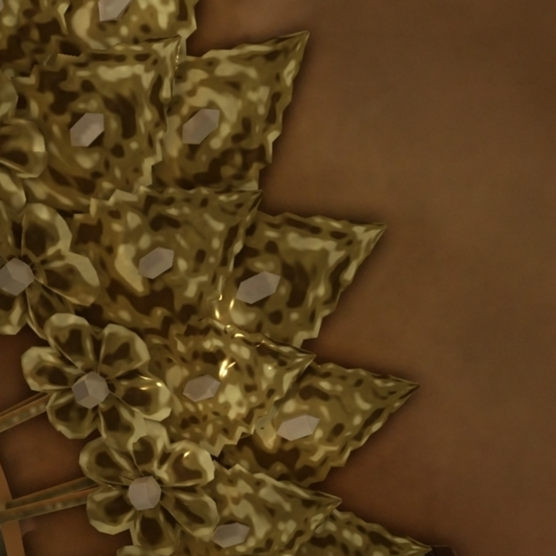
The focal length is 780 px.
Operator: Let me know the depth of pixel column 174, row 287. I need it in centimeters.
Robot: Approximately 12.8 cm.
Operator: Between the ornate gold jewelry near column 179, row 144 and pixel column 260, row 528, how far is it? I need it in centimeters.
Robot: Approximately 6.7 cm.
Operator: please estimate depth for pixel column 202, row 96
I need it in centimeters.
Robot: Roughly 13.2 cm.
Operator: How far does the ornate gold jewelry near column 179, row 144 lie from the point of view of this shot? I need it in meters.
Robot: It's roughly 0.132 m from the lens.
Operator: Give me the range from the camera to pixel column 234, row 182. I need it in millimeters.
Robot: It's about 134 mm away.
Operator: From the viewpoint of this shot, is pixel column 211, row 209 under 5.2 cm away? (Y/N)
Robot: N
